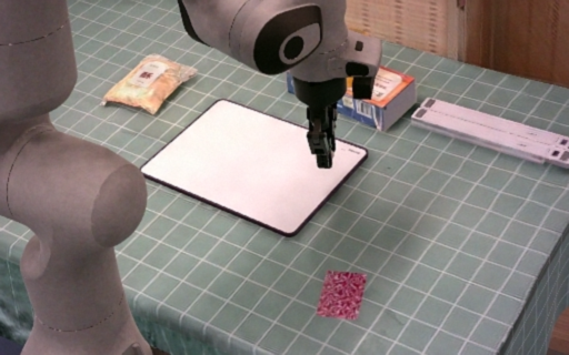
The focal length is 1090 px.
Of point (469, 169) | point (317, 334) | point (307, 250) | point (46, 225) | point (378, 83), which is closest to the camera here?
point (46, 225)

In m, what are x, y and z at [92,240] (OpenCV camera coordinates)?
(-0.200, 0.066, 1.135)

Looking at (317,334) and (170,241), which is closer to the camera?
(317,334)

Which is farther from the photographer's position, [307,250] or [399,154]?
[399,154]

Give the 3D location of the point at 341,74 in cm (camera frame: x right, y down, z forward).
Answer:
(7.7, -13.8, 146.3)

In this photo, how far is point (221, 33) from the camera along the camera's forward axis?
1.382 m

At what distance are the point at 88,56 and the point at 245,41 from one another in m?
0.717

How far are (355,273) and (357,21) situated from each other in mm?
630

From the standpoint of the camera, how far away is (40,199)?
1.134m

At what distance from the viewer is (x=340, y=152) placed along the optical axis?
171.4 cm

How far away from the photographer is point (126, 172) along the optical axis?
3.730 feet

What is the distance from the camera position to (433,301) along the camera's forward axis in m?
1.468

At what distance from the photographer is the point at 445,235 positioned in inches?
61.49

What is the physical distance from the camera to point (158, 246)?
5.231ft

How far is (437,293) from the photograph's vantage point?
58.20 inches

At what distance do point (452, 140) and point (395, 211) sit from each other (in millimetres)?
189

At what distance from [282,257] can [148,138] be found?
0.373 m
